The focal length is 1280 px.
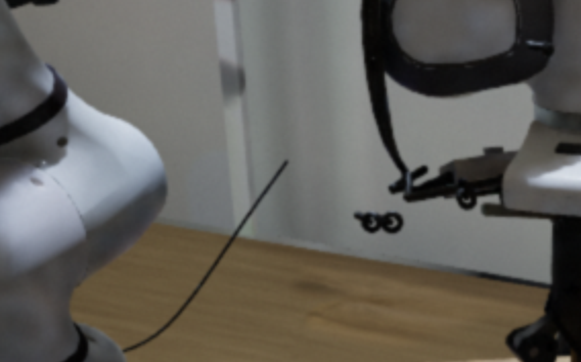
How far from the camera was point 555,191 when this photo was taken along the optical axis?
64.7 cm

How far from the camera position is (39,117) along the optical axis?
90.5 centimetres

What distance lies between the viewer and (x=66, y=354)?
910 millimetres

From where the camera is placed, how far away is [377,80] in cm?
70.8

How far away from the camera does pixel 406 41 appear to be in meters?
0.693

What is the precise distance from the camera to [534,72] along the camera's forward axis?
0.679 metres

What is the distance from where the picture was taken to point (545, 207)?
0.654 meters

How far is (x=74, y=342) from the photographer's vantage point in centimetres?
91.5

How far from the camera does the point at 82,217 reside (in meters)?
0.906
